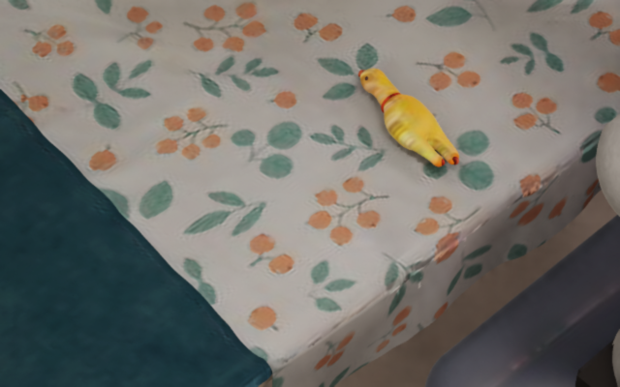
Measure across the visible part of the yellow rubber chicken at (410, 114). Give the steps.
True size ≈ 4.3 cm
Opposite edges: (390, 135), (422, 103)
Size in the image = √((422 − 390)² + (135 − 103)²) = 45 px
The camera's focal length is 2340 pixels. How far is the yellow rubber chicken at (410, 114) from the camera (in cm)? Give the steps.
Depth = focal length × true size / size in the image = 2340 × 4.3 / 45 = 223.6 cm
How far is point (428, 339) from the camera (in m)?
2.92
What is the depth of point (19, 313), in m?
2.13
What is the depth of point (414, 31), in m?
2.34
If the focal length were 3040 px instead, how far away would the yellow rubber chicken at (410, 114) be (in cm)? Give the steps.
Depth = focal length × true size / size in the image = 3040 × 4.3 / 45 = 290.5 cm
